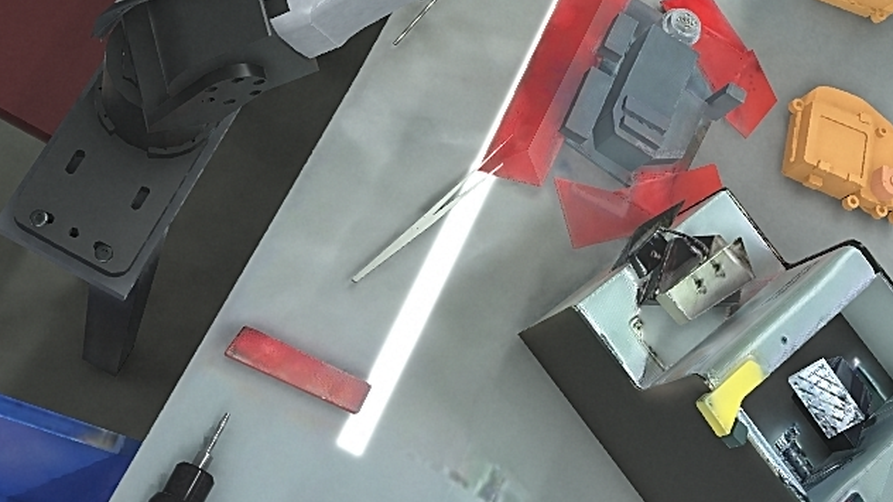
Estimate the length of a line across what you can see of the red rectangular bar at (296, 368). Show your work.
Actual span ≈ 8.1 cm
Opposite edges: (233, 339), (365, 401)
Span in pixels = √((365 − 233)² + (401 − 339)²) = 146 px
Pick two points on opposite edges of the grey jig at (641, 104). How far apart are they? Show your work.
Actual span ≈ 11.2 cm
Opposite edges: (593, 163), (700, 34)
Span in pixels = √((700 − 593)² + (163 − 34)²) = 168 px
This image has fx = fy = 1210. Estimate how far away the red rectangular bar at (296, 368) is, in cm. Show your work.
Distance = focal length × actual span / span in pixels = 1210 × 8.1 / 146 = 67.1 cm
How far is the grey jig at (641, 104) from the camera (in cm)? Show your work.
Distance = focal length × actual span / span in pixels = 1210 × 11.2 / 168 = 80.7 cm
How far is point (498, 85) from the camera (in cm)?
76.5
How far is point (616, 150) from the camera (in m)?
0.752
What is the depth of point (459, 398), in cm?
69.9
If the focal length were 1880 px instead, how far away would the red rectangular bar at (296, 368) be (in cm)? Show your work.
Distance = focal length × actual span / span in pixels = 1880 × 8.1 / 146 = 104.3 cm
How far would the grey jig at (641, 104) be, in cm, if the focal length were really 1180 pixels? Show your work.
Distance = focal length × actual span / span in pixels = 1180 × 11.2 / 168 = 78.7 cm
